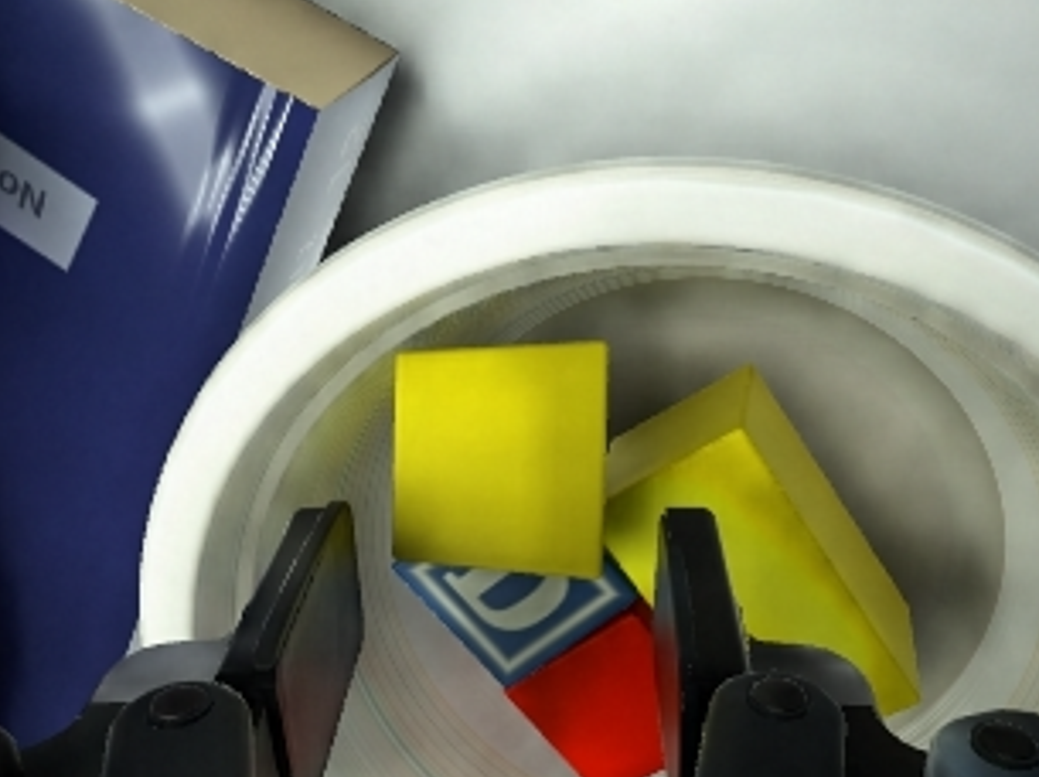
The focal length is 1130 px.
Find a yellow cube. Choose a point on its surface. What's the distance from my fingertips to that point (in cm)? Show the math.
Where the fingertips would meet: at (504, 571), depth ≈ 14.6 cm
Yellow cube: at (468, 478), depth ≈ 14.6 cm
Forward = object depth - fingertip depth = 14.6 - 14.6 = 0.0 cm
Right of the fingertips ≈ -0.5 cm
Down from the fingertips ≈ -1.2 cm
Distance = √(forward² + right² + down²) = √(0.0² + (-0.5)² + (-1.2)²) = 1.3 cm
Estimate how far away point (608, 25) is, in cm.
17.4
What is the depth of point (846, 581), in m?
0.173
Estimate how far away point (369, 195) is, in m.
0.194
